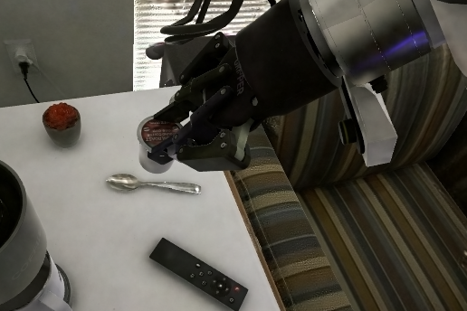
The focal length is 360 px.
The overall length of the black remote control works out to 15.1 cm.
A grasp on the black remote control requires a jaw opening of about 3.8 cm.
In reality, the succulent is 5.8 cm wide.
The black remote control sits 52.7 cm from the camera.
